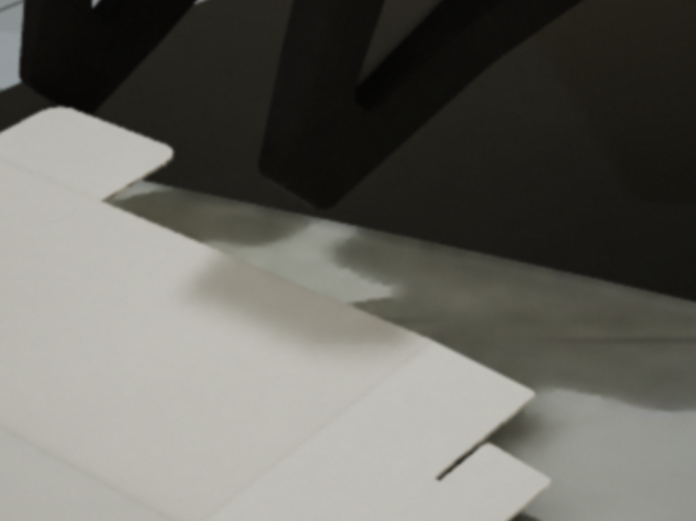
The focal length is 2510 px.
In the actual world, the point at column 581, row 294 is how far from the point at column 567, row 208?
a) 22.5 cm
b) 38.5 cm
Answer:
a) 22.5 cm
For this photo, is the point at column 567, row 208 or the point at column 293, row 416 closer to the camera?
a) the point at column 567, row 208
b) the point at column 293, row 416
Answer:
b) the point at column 293, row 416
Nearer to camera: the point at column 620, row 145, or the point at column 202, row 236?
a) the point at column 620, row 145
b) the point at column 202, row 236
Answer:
b) the point at column 202, row 236
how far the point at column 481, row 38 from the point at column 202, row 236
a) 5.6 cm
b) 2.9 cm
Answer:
a) 5.6 cm
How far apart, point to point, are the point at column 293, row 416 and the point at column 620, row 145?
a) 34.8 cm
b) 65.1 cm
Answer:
a) 34.8 cm
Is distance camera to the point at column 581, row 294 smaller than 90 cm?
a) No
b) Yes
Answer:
b) Yes
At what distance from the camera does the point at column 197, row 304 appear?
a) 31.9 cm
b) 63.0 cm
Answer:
a) 31.9 cm
